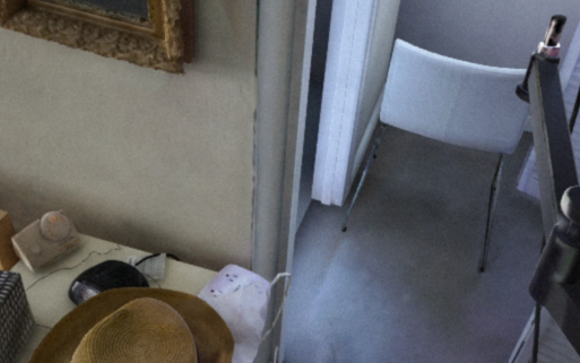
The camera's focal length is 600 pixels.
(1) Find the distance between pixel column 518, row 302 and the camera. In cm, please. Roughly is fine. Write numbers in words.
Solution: Two hundred centimetres
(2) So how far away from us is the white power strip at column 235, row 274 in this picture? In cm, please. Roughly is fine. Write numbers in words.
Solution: One hundred nine centimetres
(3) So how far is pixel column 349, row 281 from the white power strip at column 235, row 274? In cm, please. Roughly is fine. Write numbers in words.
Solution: One hundred one centimetres
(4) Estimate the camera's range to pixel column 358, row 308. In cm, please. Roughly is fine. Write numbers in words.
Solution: One hundred ninety-five centimetres
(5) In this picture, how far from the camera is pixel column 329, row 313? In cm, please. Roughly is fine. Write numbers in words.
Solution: One hundred ninety-two centimetres
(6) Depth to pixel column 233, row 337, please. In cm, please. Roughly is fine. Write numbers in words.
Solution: Ninety-nine centimetres
